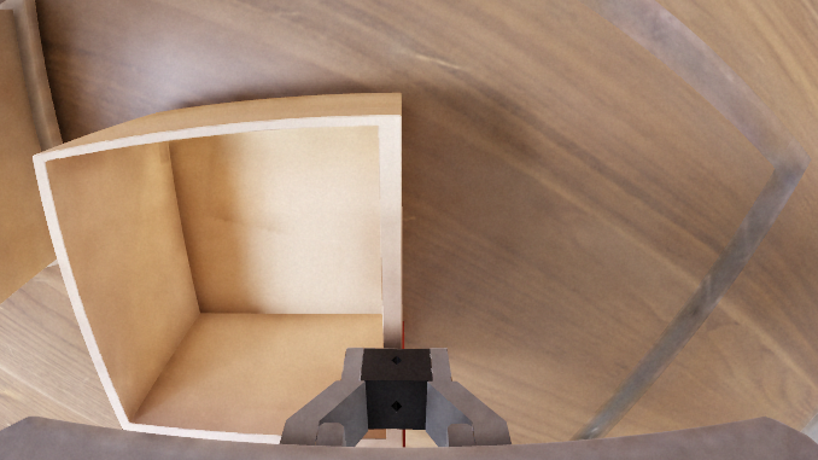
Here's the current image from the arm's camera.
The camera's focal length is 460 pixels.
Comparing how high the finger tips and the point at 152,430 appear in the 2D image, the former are higher.
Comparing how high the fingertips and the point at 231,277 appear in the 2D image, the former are lower.
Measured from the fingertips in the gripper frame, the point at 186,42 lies 9 centimetres left, 10 centimetres up and 9 centimetres forward.
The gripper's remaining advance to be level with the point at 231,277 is 9 centimetres.
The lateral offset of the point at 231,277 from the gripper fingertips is 8 centimetres left.
